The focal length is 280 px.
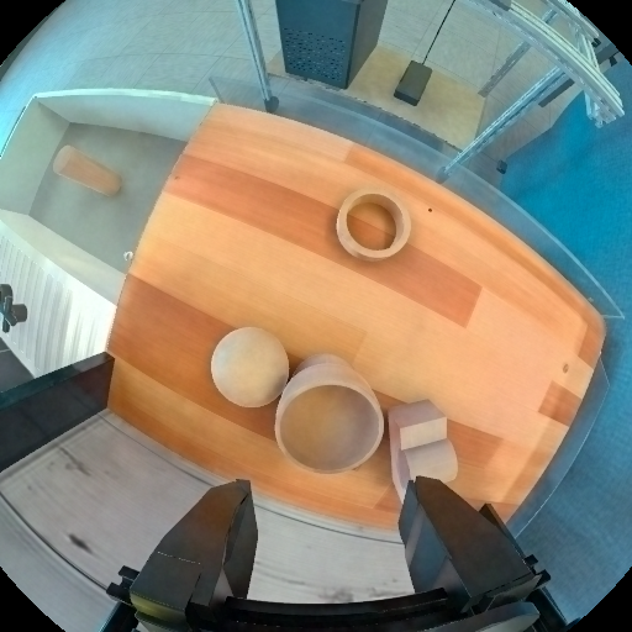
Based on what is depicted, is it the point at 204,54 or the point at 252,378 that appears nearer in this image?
the point at 252,378

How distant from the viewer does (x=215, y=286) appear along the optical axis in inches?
6.33

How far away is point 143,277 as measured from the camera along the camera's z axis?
0.16m

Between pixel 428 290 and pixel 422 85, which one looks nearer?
pixel 428 290

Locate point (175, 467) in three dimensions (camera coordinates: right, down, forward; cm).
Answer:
(-9.8, 10.5, 15.7)

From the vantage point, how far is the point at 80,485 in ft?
0.31

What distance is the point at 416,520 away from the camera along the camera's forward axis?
57 millimetres

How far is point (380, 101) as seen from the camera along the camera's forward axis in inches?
19.36

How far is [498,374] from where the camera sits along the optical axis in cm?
16.6

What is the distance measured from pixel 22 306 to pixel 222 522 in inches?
11.04

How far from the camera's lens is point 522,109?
0.910 ft

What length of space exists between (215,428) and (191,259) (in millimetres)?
112

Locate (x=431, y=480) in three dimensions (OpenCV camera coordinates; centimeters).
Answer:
(3.4, 4.9, 6.8)

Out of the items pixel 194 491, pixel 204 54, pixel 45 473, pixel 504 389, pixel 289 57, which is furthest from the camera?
pixel 204 54

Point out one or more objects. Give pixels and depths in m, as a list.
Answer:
- wooden ball (238, 357): 0.122 m
- wooden ring (377, 196): 0.145 m
- tall wooden cylinder (84, 164): 0.176 m
- wooden block (425, 424): 0.137 m

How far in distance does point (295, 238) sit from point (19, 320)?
10.57 inches

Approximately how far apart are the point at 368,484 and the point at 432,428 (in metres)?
0.07

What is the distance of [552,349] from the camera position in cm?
16.4
